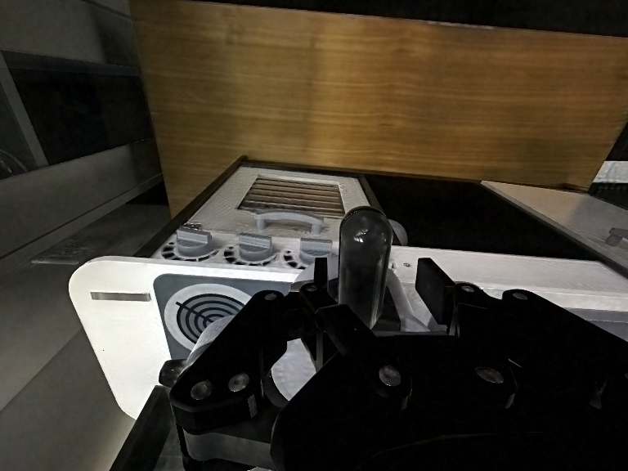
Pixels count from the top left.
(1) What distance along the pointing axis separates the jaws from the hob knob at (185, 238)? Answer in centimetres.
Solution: 14.1 centimetres.
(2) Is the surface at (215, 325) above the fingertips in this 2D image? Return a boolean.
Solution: False.
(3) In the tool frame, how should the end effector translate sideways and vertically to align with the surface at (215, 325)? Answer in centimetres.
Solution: 13.8 centimetres to the left; 10.2 centimetres down.
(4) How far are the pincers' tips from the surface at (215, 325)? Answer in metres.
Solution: 0.191 metres.
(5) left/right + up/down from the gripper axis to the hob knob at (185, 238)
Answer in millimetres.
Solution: 187 millimetres to the left; 26 millimetres down.
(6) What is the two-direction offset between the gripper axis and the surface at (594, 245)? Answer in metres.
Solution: 0.376 metres to the right; 0.062 metres down.
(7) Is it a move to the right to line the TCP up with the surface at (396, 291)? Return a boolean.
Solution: True
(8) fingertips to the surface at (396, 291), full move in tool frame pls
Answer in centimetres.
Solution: 3.2 centimetres to the right; 3.9 centimetres down; 4.3 centimetres forward.
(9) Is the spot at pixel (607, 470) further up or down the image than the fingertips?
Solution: Down.
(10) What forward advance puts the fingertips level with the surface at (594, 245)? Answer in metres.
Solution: 0.230 metres.
